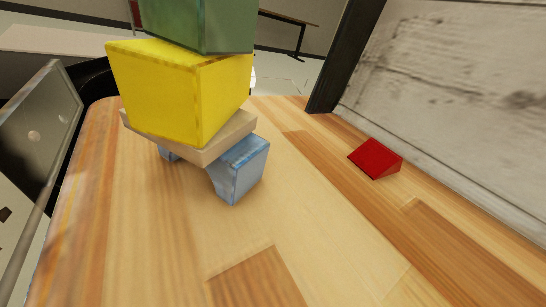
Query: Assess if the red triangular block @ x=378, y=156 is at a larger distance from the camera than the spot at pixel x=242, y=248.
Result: yes
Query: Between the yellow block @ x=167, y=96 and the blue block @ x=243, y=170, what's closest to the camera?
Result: the yellow block
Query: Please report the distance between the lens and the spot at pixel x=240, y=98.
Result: 0.093 meters
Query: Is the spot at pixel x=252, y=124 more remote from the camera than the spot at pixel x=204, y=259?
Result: yes
